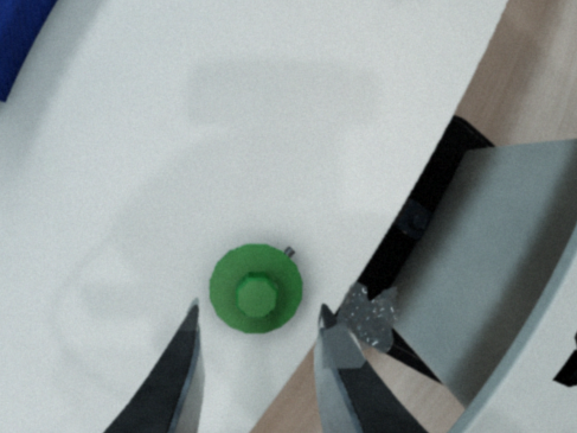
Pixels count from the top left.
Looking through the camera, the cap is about 14.2 cm away.
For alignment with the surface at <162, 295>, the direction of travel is left.
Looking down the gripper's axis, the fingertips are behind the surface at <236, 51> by 9.3 cm.
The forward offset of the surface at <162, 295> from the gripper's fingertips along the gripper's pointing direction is 3.6 cm.
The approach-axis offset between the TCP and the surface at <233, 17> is 10.2 cm.
